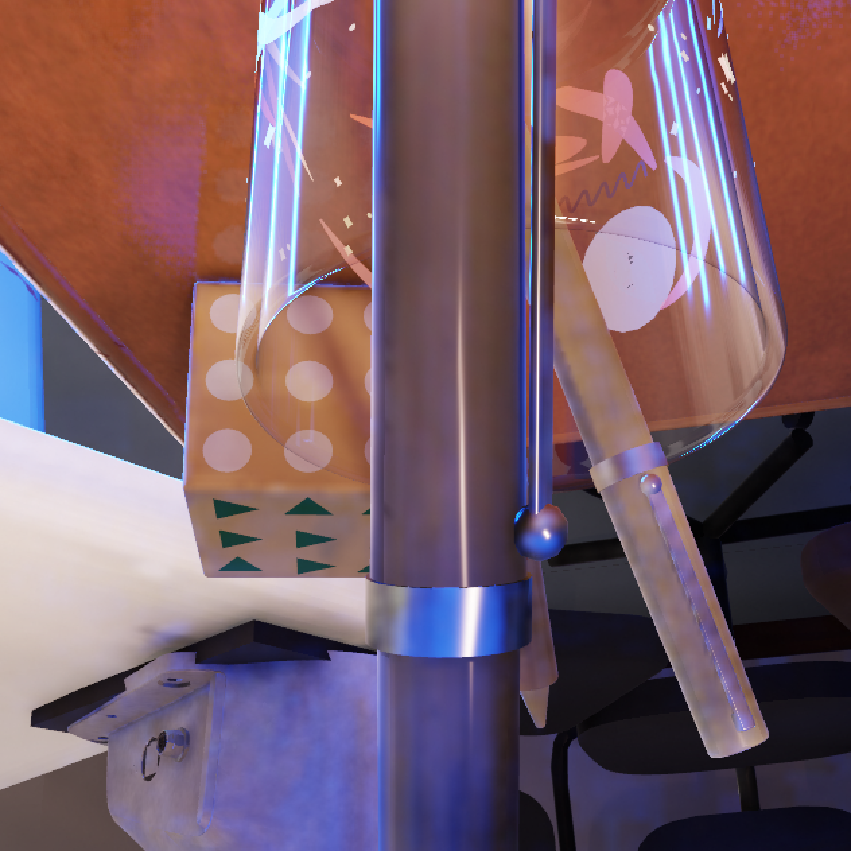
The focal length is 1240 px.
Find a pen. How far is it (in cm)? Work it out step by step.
Position in the image: (430, 434)
Edges: (370, 515), (565, 518)
Size in pixels = sqrt((565 - 370)^2 + (518 - 515)^2) = 195 px
Physical size ≈ 1.1 cm
Distance = focal length * physical size / size in pixels = 1240 * 1.1 / 195 = 7.0 cm
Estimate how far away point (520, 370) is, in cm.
7.2
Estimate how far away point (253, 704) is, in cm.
61.6
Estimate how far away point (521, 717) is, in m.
1.855
